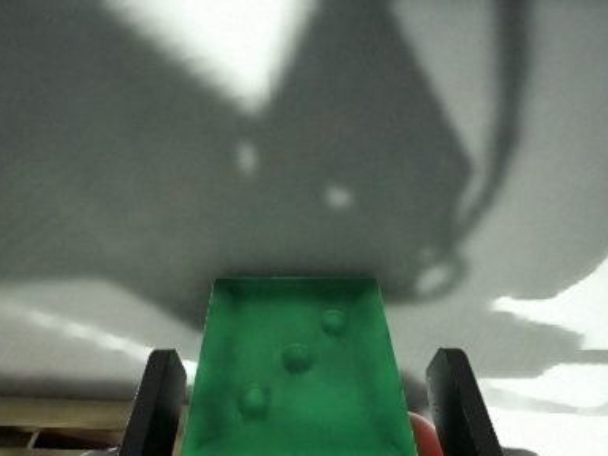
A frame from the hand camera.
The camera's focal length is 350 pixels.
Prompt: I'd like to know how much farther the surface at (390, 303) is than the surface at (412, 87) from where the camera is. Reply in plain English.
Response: Behind the surface at (412, 87), at a greater camera distance, sits the surface at (390, 303), by 54 mm.

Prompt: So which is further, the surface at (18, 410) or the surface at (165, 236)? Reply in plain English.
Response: Between the surface at (18, 410) and the surface at (165, 236), the more distant from the lens is the surface at (18, 410).

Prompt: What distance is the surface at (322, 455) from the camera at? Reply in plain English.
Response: The distance between the lens and the surface at (322, 455) is 78 mm.

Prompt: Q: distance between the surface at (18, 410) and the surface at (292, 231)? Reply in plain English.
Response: The distance of the surface at (18, 410) from the surface at (292, 231) is about 187 mm.

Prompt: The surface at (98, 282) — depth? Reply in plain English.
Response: The distance between the lens and the surface at (98, 282) is 117 mm.

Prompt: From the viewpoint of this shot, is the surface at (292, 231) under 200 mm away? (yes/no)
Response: yes

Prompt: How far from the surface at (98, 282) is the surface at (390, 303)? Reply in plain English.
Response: The surface at (390, 303) and the surface at (98, 282) sit about 102 mm from each other.

